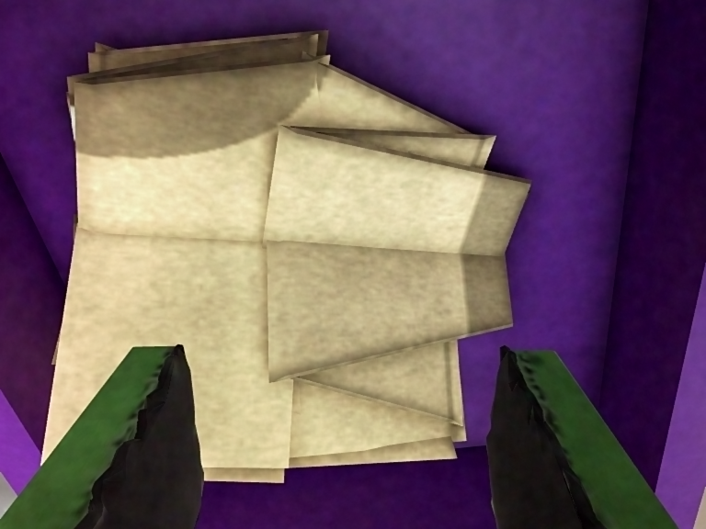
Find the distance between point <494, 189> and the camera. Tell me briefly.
22.8 centimetres or so.
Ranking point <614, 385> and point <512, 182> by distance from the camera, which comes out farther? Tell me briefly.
Point <614, 385> sits farther back.
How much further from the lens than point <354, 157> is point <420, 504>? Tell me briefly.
10.1 centimetres.
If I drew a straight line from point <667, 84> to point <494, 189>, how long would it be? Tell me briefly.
7.0 centimetres
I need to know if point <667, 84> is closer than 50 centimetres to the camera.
Yes.
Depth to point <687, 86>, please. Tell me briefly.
It's 19.0 centimetres away.
